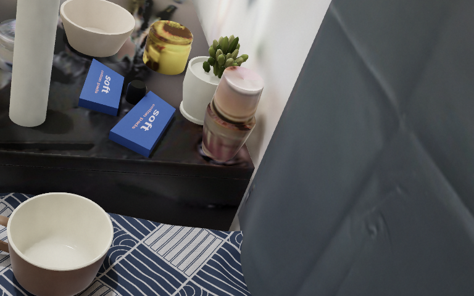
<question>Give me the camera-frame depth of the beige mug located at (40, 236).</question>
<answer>It's roughly 24.8 inches from the lens.</answer>
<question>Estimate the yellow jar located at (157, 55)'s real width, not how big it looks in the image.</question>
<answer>Close to 2.6 inches.</answer>
